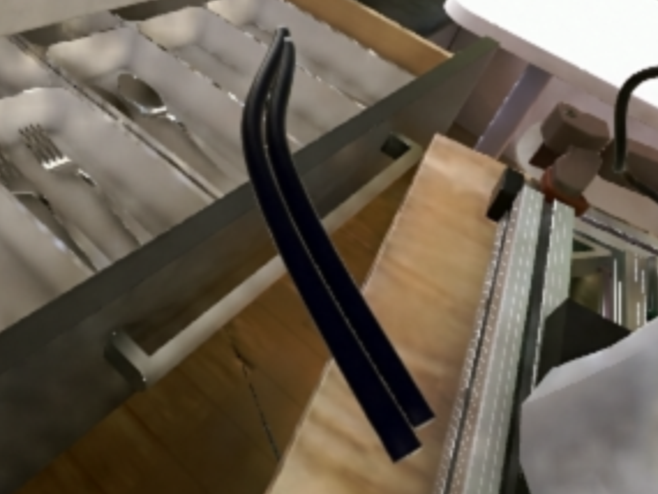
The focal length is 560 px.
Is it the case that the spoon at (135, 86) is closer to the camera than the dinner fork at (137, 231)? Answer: No
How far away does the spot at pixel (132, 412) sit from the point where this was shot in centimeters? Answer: About 110.7 centimetres
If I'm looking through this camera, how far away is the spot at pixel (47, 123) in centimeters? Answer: About 48.8 centimetres
